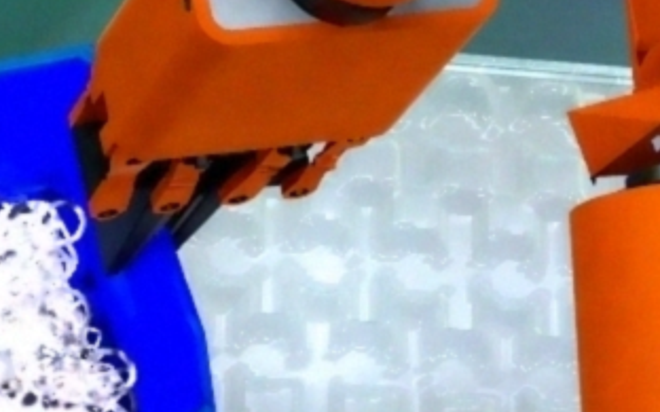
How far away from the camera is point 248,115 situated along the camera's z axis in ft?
3.345

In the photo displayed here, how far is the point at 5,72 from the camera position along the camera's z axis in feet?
3.811

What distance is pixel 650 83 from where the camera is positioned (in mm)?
863

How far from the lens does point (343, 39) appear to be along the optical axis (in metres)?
0.981

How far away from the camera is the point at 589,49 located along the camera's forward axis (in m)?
1.475

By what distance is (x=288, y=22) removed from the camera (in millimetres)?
974
